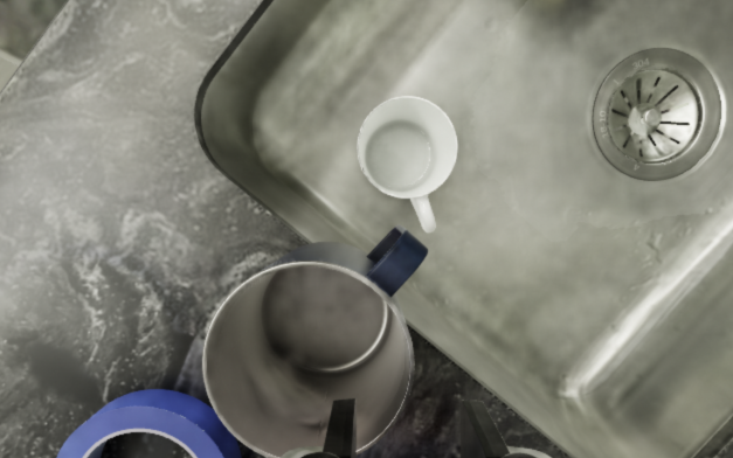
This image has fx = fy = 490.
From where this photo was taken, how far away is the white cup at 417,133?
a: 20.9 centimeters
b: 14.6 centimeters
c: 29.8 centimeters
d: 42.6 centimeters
d
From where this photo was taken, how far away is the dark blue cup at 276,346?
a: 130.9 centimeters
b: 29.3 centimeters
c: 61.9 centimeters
b
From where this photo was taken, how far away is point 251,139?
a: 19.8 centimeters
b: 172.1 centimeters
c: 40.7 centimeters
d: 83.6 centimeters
c
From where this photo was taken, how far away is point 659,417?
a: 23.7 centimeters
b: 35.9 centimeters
b
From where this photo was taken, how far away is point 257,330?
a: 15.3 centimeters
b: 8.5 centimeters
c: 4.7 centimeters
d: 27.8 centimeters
d
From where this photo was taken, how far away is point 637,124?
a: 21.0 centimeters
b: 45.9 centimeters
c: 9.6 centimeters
b
